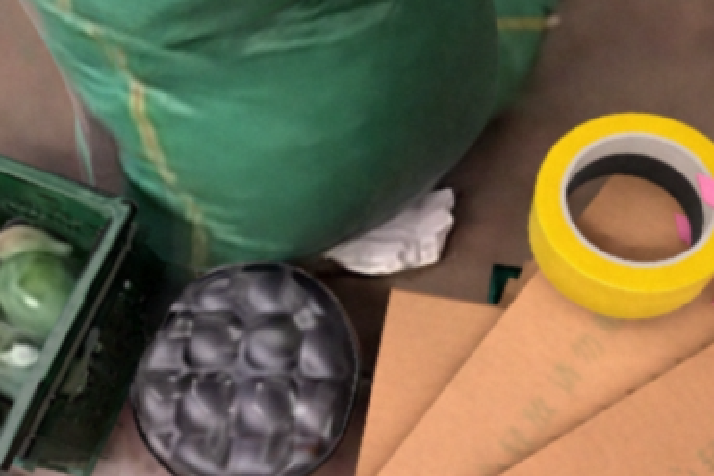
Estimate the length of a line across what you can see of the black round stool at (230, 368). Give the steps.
Real span ≈ 28.8 cm
Endpoints: (161, 322), (342, 443)
Apparent span = √((342 − 161)² + (443 − 322)²) = 218 px
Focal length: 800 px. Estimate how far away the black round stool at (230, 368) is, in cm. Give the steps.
Distance = focal length × real span ÷ apparent span = 800 × 28.8 ÷ 218 = 105.7 cm
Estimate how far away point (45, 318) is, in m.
1.073
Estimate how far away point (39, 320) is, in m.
1.074
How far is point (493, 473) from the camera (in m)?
0.437
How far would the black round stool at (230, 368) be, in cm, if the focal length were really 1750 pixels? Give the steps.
Distance = focal length × real span ÷ apparent span = 1750 × 28.8 ÷ 218 = 231.2 cm
